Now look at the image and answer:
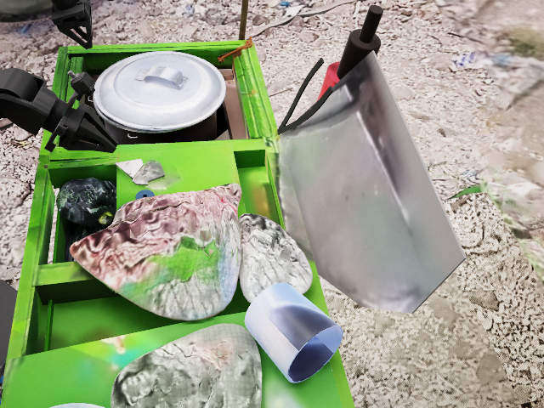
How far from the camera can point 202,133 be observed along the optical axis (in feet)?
3.991

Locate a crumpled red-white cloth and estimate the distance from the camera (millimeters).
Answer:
[163,250], 842 millimeters

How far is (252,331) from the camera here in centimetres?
77.5

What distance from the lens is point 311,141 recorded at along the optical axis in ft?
3.423

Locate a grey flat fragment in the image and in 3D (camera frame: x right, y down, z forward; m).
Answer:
[150, 171], at (-0.215, -0.058, 1.041)

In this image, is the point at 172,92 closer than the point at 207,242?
No

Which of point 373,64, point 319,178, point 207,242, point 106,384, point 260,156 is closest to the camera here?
point 106,384

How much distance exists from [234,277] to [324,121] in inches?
13.17

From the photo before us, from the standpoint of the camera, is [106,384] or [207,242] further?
[207,242]

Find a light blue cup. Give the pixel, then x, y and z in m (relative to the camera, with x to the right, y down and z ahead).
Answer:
[292, 338], at (0.026, 0.166, 0.721)

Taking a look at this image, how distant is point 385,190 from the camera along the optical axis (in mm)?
853

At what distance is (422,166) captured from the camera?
0.800 metres

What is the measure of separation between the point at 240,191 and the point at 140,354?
1.071 feet

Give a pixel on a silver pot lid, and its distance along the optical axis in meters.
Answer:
(164,80), 1.191 meters

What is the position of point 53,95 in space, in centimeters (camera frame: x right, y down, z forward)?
(-35.4, -17.5, 94.8)

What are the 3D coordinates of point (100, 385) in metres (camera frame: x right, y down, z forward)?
(-0.223, 0.236, 0.761)

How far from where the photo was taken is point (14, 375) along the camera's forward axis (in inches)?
30.17

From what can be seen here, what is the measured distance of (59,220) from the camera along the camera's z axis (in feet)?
3.326

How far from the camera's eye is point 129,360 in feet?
2.583

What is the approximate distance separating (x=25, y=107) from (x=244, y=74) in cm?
51.7

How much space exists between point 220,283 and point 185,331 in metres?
0.084

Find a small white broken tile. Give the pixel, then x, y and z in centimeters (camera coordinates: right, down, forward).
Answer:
(127, 167), at (-25.7, -6.6, 104.4)
